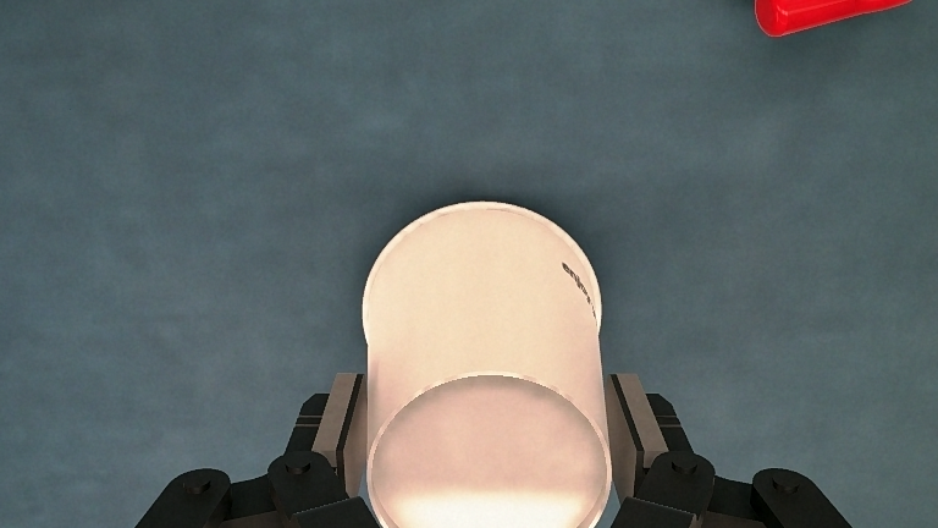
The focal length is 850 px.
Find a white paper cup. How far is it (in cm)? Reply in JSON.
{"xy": [492, 391], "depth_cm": 18.3}
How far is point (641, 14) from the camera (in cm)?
23.8
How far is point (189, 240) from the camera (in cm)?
26.2
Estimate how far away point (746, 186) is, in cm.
25.5
